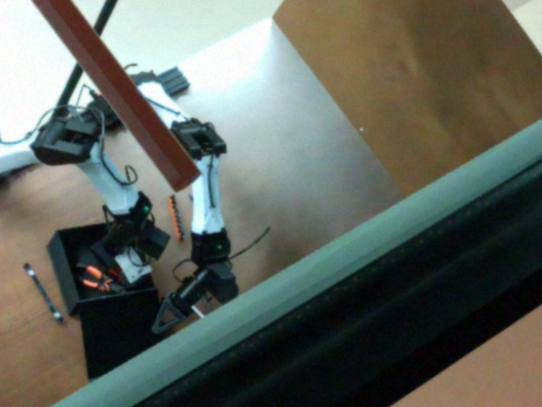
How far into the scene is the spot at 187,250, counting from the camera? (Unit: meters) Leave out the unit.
4.37
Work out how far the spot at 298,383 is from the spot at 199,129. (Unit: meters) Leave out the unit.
0.66
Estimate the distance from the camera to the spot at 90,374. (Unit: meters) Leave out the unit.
4.11
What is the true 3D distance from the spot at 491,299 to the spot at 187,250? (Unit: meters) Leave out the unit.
0.74
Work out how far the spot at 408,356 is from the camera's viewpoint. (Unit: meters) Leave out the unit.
4.10
